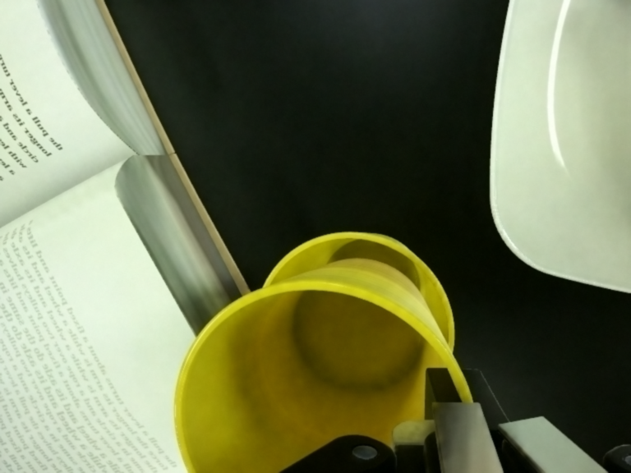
The distance between the camera and the point at (545, 447) comes out to 10.2 cm.
Looking through the camera, the point at (308, 358) is about 23.1 cm away.
Relative to the camera, the point at (479, 296) sits at a depth of 30.0 cm.
The distance between the lens and the point at (306, 263) is 26.4 cm.
Of the point at (332, 270) and the point at (242, 218), the lower depth value goes to the point at (332, 270).
The picture puts the point at (150, 159) at a depth of 29.3 cm.
Taking depth into account, the point at (332, 270) and the point at (308, 358) are 7.4 cm apart.
The distance separating the point at (150, 159) and the point at (479, 296) is roughly 17.9 cm.
